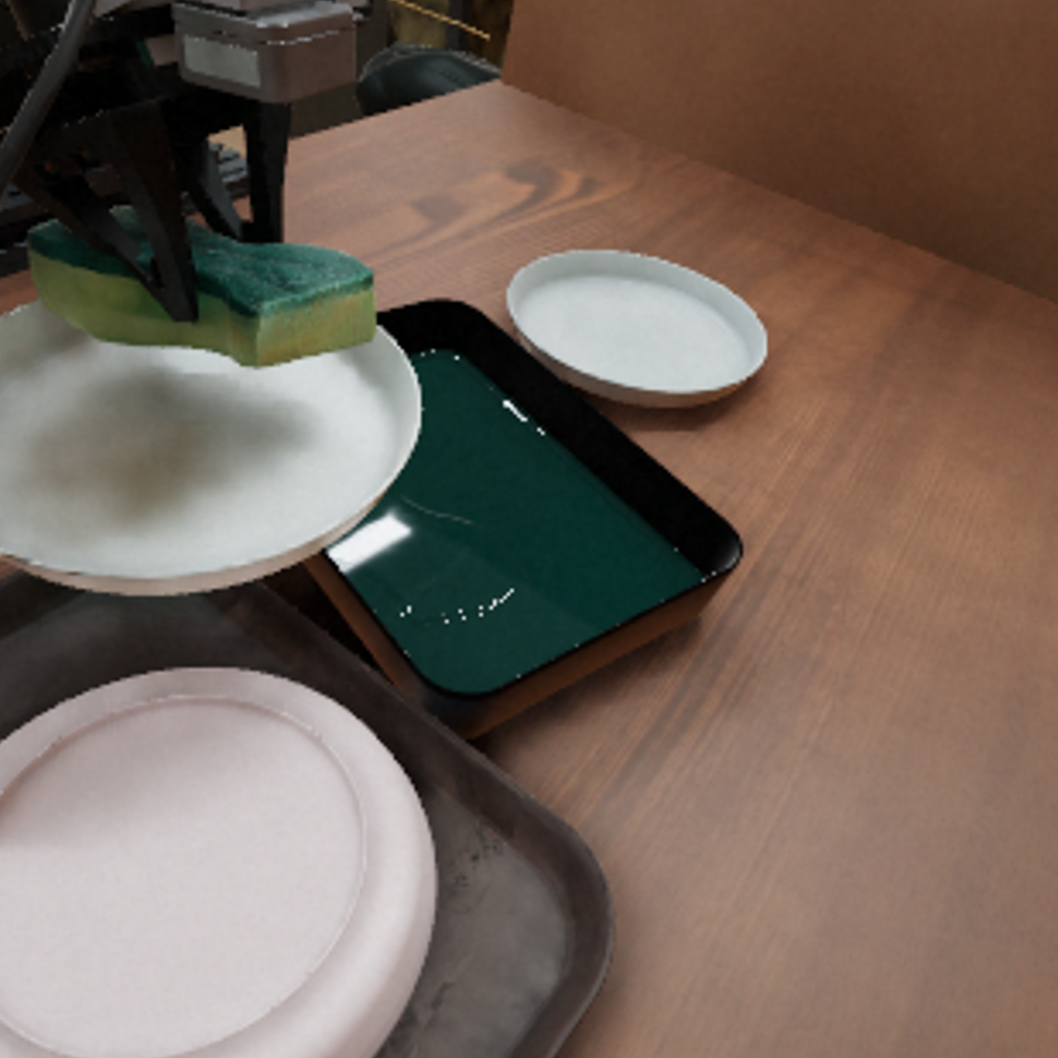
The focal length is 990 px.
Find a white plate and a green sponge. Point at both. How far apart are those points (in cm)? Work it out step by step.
White plate: at (97, 1018), depth ≈ 29.9 cm
Green sponge: at (285, 296), depth ≈ 34.8 cm
Gap in the image plane ≈ 23.1 cm
Depth gap = 34.8 − 29.9 = 4.9 cm
Total distance = √(gap in the image plane² + depth gap²) = √(23.1² + 4.9²) = 23.6 cm
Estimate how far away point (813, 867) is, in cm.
40.5
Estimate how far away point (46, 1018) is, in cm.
29.6
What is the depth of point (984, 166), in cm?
86.5
